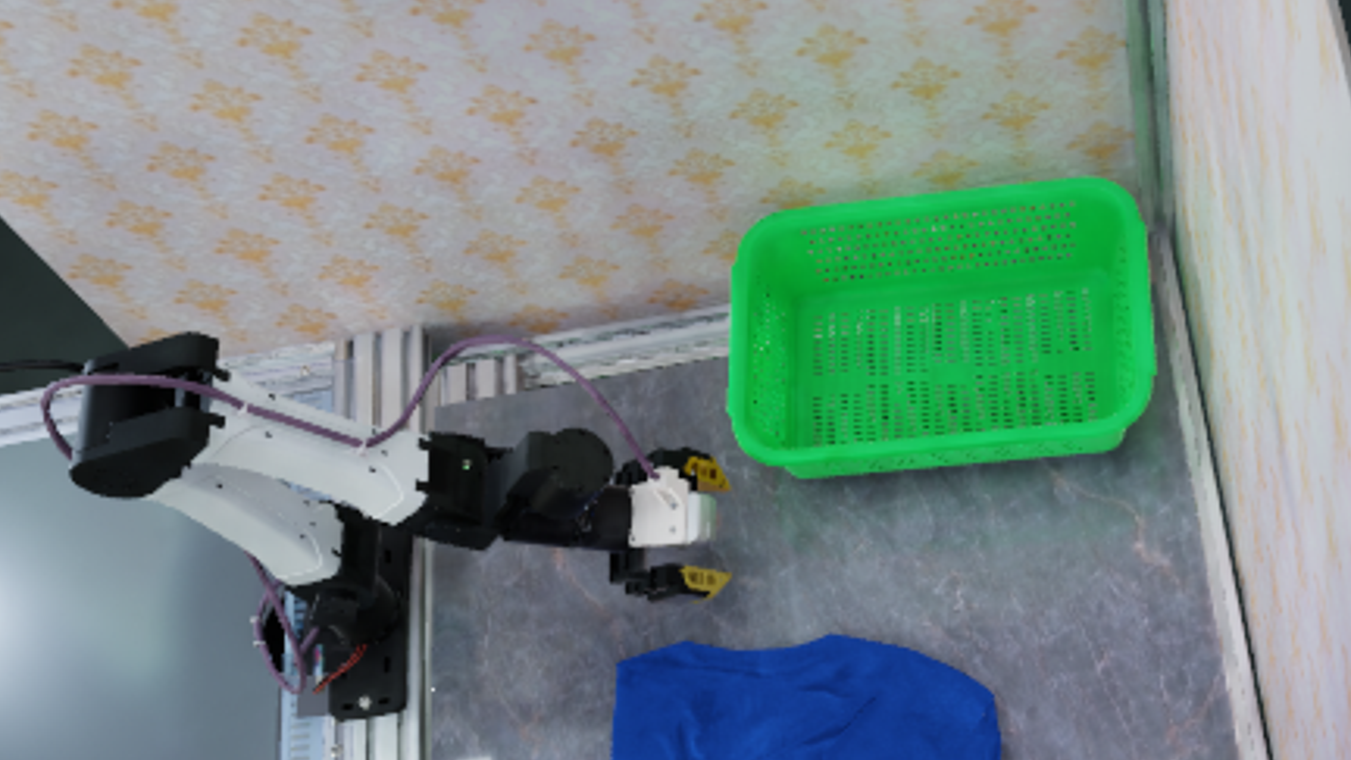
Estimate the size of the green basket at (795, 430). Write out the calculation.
Real size ~ 37.3 cm
Edges: (728, 347), (1150, 308)
Size in the image = sqrt((1150 - 728)**2 + (347 - 308)**2) = 424 px
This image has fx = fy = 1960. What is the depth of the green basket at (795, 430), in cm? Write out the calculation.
Distance = focal length * real size / size in the image = 1960 * 37.3 / 424 = 172.4 cm
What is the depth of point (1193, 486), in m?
1.732
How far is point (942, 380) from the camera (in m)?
1.805
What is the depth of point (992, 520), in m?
1.744
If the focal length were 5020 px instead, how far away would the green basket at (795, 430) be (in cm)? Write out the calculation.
Distance = focal length * real size / size in the image = 5020 * 37.3 / 424 = 441.6 cm
